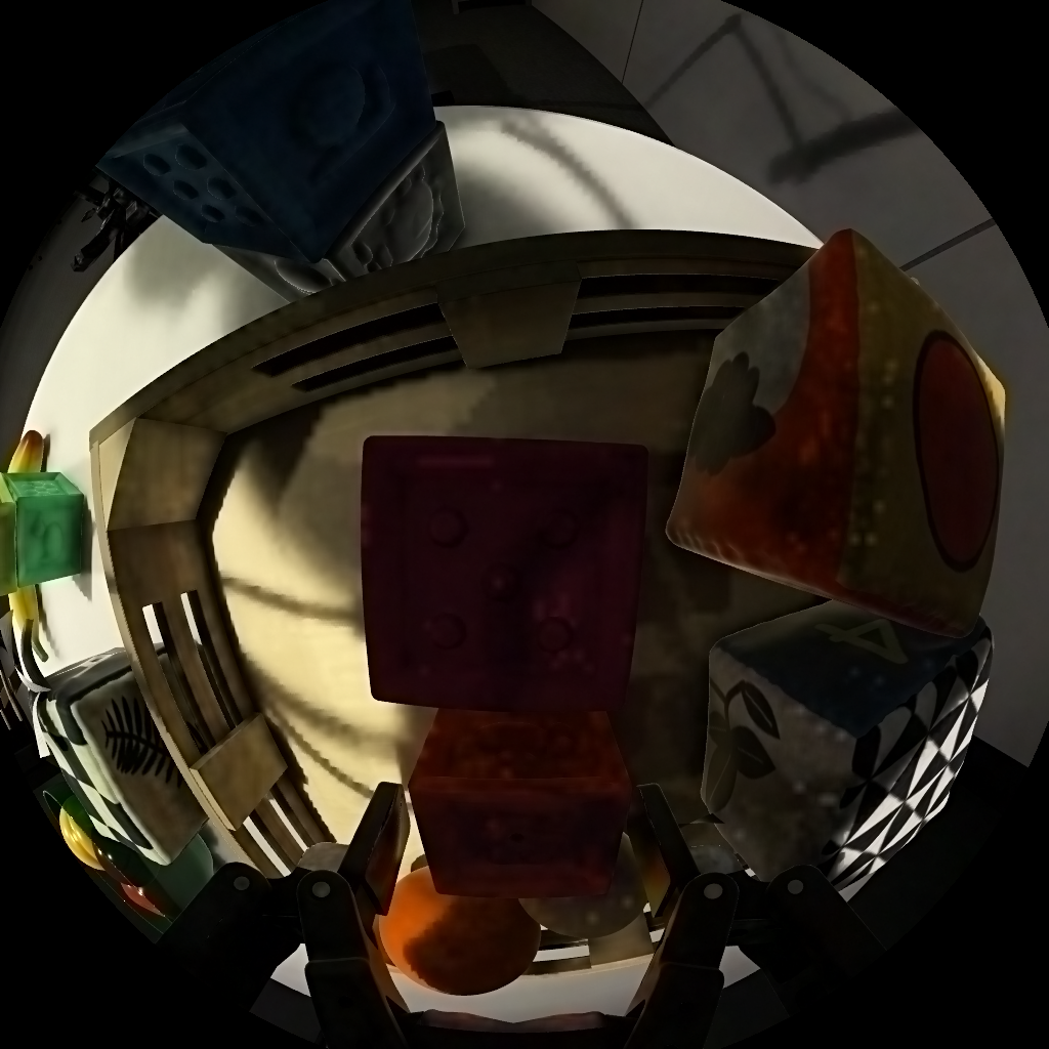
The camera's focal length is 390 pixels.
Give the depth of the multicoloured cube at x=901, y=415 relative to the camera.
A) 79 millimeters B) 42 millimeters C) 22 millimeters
B) 42 millimeters

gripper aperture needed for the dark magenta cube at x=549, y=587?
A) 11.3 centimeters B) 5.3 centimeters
B) 5.3 centimeters

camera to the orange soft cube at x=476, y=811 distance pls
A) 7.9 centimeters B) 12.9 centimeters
A) 7.9 centimeters

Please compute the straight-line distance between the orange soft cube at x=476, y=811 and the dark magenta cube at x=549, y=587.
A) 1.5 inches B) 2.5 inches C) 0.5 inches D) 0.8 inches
B) 2.5 inches

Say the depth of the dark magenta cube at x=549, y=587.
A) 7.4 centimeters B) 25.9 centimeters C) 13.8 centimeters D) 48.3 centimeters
A) 7.4 centimeters

